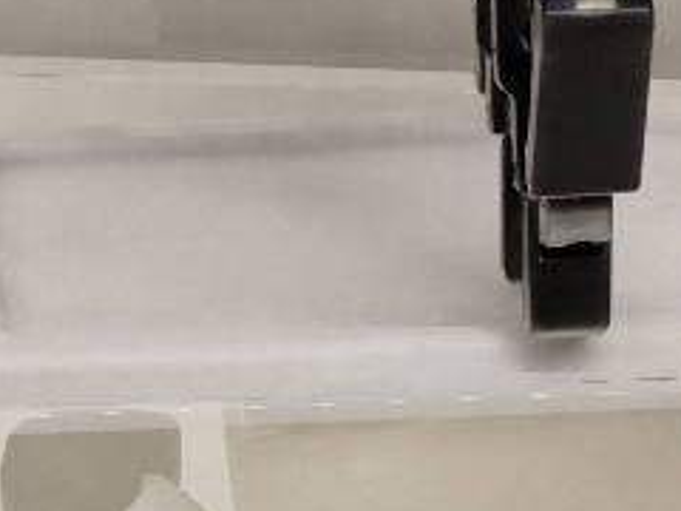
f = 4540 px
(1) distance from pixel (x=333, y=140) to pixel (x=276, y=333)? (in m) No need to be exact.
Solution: 0.2
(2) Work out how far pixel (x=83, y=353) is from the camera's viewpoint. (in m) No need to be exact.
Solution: 1.2
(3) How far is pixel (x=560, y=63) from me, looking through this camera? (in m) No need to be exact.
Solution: 1.1
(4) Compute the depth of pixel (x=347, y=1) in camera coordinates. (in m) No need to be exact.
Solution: 1.4
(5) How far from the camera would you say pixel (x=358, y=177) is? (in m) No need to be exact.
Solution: 1.3
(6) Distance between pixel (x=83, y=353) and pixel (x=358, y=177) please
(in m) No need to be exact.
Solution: 0.2
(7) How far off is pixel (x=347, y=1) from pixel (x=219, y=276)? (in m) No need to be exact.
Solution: 0.2
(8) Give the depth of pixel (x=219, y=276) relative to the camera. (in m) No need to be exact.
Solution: 1.2
